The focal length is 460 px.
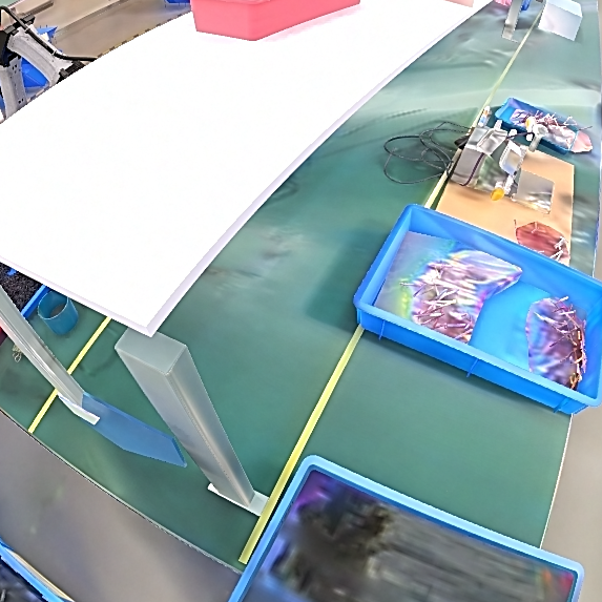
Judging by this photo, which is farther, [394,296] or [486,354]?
[394,296]

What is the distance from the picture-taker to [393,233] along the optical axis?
81.8 centimetres

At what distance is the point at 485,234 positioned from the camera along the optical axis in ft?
2.692

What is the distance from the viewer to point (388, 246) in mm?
799

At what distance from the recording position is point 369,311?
71.1cm

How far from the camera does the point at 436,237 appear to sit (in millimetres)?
869

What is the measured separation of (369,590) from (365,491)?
0.459 ft

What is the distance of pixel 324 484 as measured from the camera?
56.1 centimetres

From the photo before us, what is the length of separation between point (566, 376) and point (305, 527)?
0.530m

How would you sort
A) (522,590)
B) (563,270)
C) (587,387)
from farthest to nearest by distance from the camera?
(563,270) > (587,387) > (522,590)

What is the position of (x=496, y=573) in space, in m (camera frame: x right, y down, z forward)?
(0.232, 0.331, 0.447)

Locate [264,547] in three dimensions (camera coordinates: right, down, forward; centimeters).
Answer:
(-5.4, 29.7, 49.8)

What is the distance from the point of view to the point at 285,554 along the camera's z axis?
494mm

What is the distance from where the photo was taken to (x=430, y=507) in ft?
1.725

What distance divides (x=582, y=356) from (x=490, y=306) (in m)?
0.201

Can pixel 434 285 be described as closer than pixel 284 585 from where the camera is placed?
No

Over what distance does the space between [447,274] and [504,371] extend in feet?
0.709

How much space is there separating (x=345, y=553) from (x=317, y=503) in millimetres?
78

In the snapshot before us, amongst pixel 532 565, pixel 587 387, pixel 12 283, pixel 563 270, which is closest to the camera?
pixel 532 565

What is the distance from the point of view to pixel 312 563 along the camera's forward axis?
480 millimetres

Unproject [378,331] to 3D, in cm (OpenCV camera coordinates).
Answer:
(13.2, 5.1, 76.4)

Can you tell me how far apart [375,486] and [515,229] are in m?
0.679
